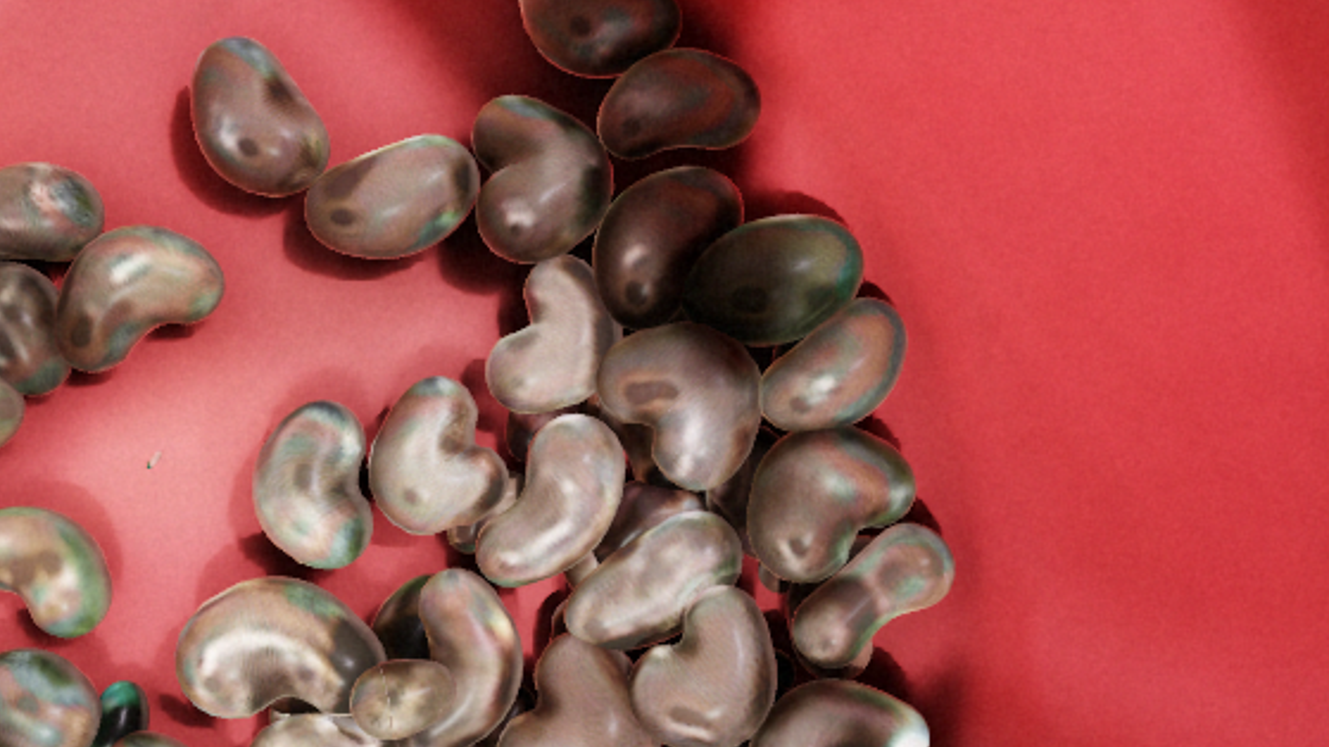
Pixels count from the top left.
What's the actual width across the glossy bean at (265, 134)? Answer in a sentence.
The real-world width of the glossy bean at (265, 134) is close to 2.2 cm.
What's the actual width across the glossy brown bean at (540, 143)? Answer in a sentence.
The real-world width of the glossy brown bean at (540, 143) is close to 2.3 cm.
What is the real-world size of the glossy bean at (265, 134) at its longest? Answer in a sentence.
Along its longest axis, the glossy bean at (265, 134) measures 3.2 cm.
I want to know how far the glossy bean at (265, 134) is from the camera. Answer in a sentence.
The z-distance from the camera to the glossy bean at (265, 134) is 24.9 cm.
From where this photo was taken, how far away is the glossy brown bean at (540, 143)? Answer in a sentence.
Looking through the camera, the glossy brown bean at (540, 143) is about 24.5 cm away.
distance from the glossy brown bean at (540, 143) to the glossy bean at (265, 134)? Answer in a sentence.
distance from the glossy brown bean at (540, 143) to the glossy bean at (265, 134) is roughly 5.1 cm
